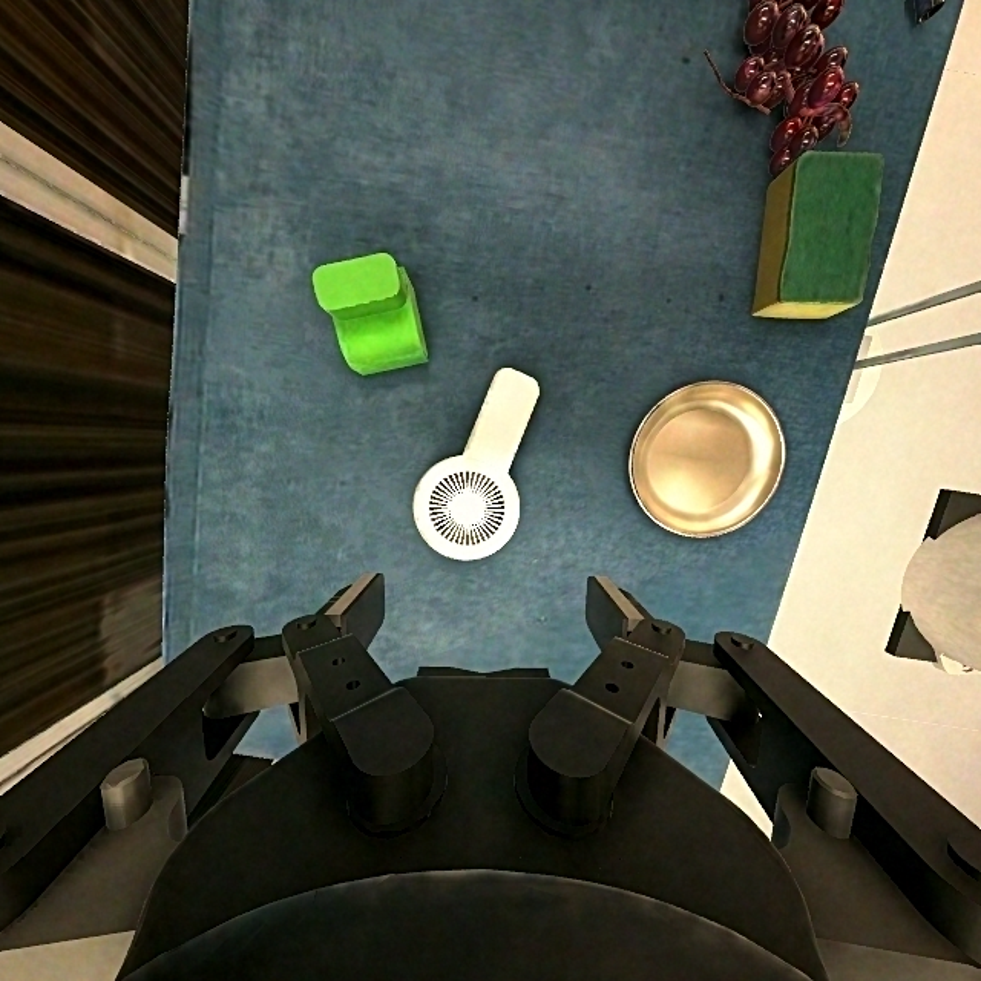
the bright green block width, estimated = 6.5 centimetres
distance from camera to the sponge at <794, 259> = 25.9 centimetres
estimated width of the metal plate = 13.9 centimetres
